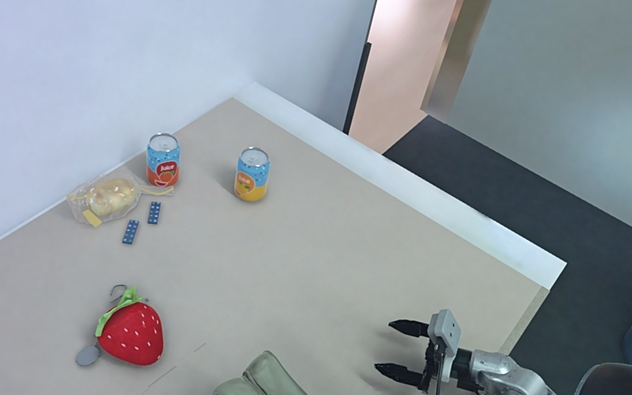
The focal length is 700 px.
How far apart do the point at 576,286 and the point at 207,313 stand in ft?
5.470

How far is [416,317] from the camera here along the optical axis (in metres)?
1.213

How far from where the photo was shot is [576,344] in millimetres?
2226

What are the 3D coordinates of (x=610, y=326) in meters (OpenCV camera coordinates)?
(0.975, 0.426, 2.307)

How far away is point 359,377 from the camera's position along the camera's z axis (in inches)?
43.60

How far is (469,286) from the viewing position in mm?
1286

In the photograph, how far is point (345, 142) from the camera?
153.0 cm

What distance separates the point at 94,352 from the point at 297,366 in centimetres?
31.0

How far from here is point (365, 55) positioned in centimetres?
205.8

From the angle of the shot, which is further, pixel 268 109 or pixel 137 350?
pixel 268 109

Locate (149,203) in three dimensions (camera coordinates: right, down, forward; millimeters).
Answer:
(-311, 11, 1299)

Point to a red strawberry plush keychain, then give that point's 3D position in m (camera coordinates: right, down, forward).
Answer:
(137, 337), at (-0.265, 0.208, 1.037)

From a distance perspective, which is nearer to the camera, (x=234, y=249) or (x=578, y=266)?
(x=234, y=249)

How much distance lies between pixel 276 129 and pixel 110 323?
61.6 centimetres

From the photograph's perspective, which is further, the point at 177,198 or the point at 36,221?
the point at 177,198

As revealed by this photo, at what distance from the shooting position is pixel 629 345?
220.1cm

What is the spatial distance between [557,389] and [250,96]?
1.287m

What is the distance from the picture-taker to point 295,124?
60.86 inches

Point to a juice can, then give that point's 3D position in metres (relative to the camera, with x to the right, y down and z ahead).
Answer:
(168,147), at (-0.272, -0.093, 1.284)

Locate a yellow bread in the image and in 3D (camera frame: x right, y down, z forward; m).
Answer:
(86,208), at (-0.399, 0.020, 1.213)
